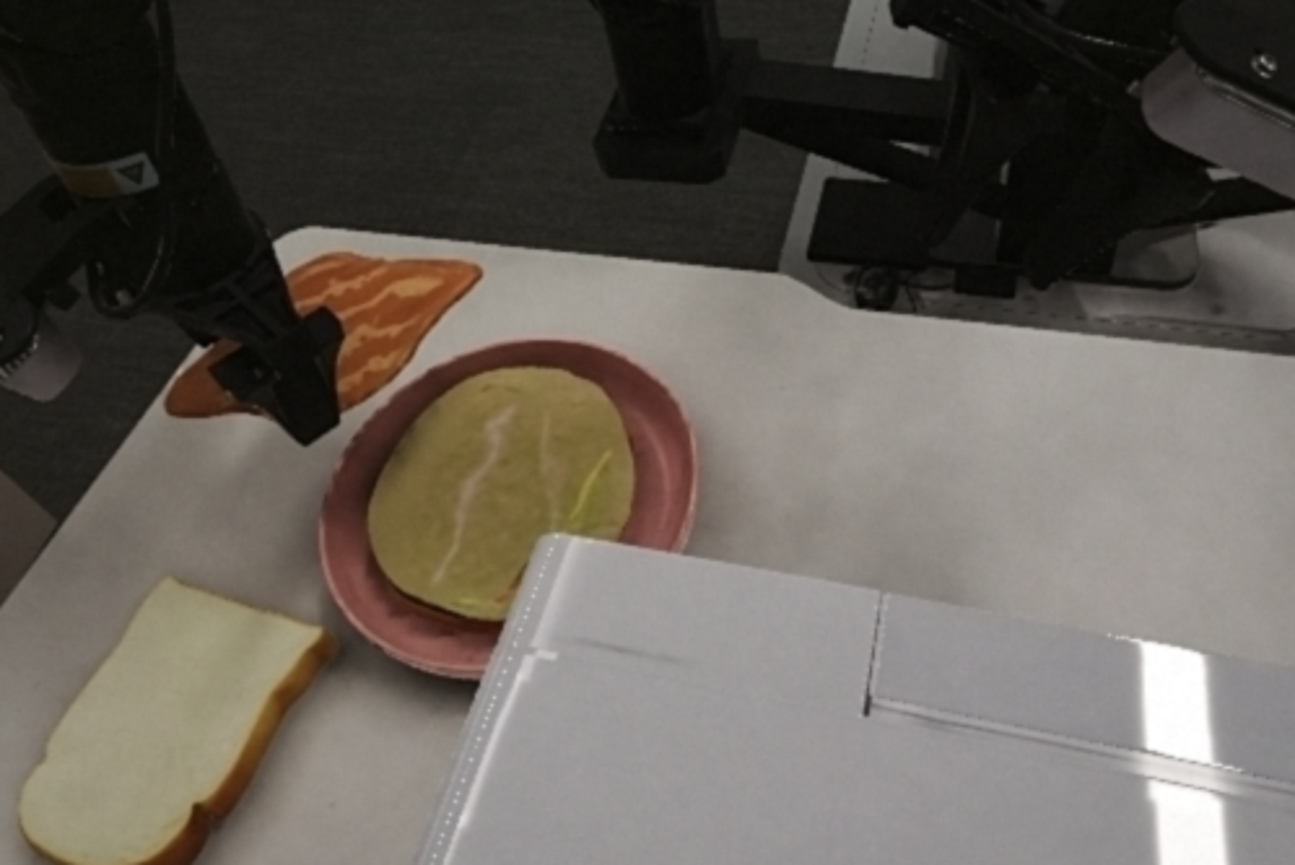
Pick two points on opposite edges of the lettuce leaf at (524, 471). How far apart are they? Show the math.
Actual size ≈ 15.5 cm
Edges: (382, 571), (616, 408)
Apparent size = √((616 - 382)² + (571 - 408)²) = 285 px
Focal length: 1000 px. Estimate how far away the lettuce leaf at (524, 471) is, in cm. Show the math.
Depth = focal length · actual size / apparent size = 1000 · 15.5 / 285 = 54.4 cm
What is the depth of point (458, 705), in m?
0.503
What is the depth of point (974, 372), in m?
0.607
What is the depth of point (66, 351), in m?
0.385
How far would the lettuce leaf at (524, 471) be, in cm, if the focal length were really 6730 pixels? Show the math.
Depth = focal length · actual size / apparent size = 6730 · 15.5 / 285 = 366.0 cm
